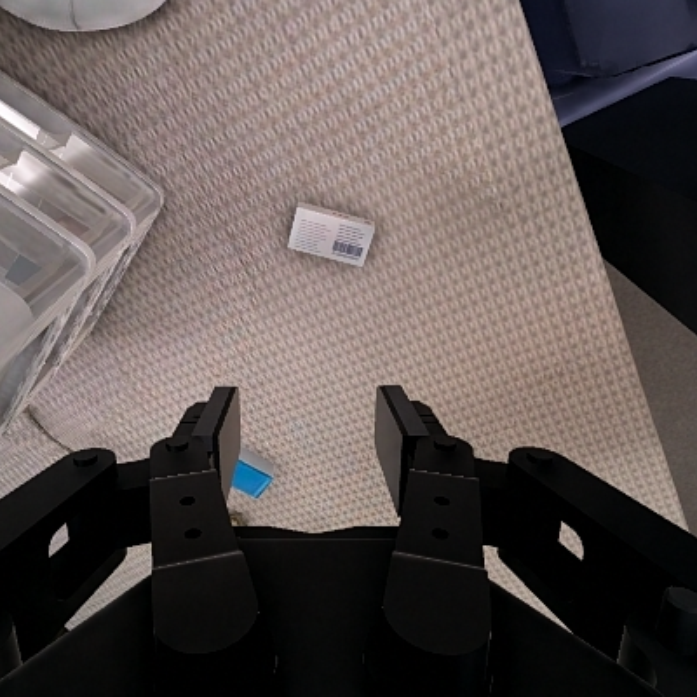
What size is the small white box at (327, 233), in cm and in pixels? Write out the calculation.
Actual size: about 5.5 cm
Edges: (292, 224), (369, 244)
Size in pixels = sqrt((369 - 292)^2 + (244 - 224)^2) = 80 px
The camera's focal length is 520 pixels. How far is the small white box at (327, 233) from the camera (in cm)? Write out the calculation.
Depth = focal length * actual size / size in pixels = 520 * 5.5 / 80 = 35.8 cm
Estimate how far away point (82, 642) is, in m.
0.07
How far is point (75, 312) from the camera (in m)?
0.34
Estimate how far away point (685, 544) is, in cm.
8.1
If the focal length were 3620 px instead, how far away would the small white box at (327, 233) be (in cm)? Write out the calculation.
Depth = focal length * actual size / size in pixels = 3620 * 5.5 / 80 = 248.9 cm
